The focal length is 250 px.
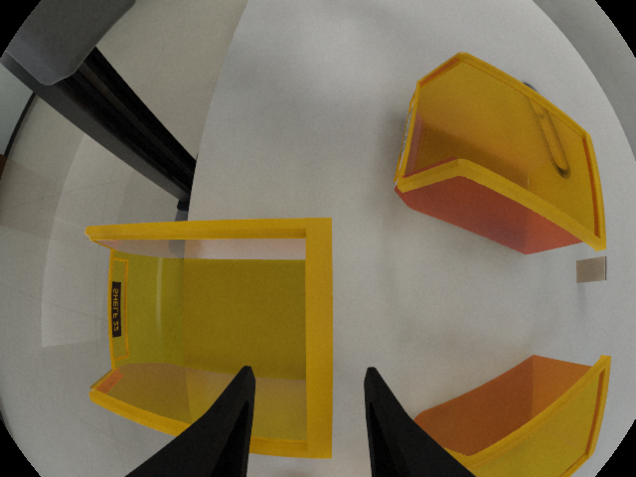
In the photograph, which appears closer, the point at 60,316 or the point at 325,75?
the point at 325,75

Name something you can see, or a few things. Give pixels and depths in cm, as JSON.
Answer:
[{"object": "yellow-orange bin", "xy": [214, 291], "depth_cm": 25.7}, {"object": "small rectangular block", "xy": [596, 265], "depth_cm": 21.0}]

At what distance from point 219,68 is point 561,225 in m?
1.775

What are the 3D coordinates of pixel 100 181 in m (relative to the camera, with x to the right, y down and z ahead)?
(-1.364, -0.359, 1.140)

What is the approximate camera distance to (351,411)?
0.229 meters

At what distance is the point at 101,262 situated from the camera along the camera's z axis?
3.407 feet

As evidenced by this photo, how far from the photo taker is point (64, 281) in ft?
3.341

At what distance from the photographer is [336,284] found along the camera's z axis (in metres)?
0.258

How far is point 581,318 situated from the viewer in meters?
0.233

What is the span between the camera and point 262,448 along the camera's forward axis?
113mm

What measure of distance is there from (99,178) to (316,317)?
1768mm

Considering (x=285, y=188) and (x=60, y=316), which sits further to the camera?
(x=60, y=316)

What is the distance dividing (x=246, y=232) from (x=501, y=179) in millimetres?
177

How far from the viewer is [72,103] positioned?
0.231 meters

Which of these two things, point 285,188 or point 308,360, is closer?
point 308,360

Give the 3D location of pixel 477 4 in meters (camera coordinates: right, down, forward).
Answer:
(0.463, -0.679, 0.393)

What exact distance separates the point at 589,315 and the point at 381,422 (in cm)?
47.6

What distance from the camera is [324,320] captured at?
0.424 ft
